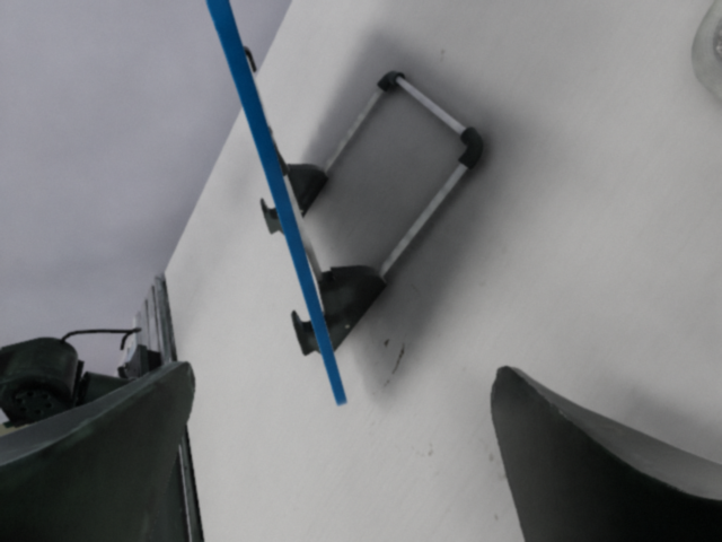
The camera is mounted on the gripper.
the whiteboard stand at pixel x=340, y=286/pixel x=583, y=185 farther from lens:
whiteboard stand at pixel x=340, y=286
pixel x=260, y=267/pixel x=326, y=288 farther from lens:
pixel x=260, y=267
pixel x=153, y=160/pixel x=675, y=495 farther from lens:
pixel x=153, y=160
pixel x=478, y=177/pixel x=575, y=285 farther from lens:
pixel x=478, y=177
real distance the whiteboard stand at pixel x=340, y=286 to pixel x=260, y=267 (centimeters):
21.2
